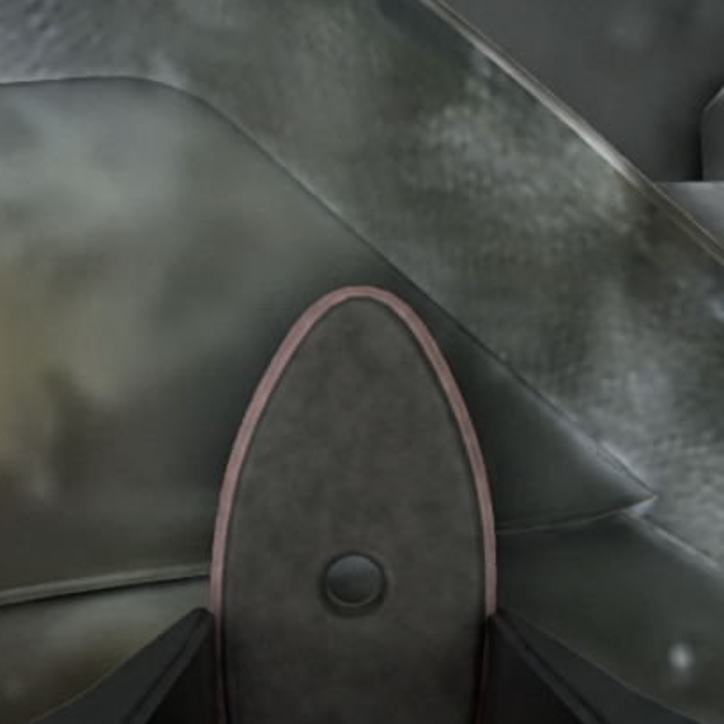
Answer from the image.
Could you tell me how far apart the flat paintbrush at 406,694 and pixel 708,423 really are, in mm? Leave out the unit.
46
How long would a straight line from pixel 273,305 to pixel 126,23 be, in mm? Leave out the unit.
39
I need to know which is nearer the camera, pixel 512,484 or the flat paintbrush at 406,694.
flat paintbrush at 406,694
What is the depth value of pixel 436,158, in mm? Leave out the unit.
127
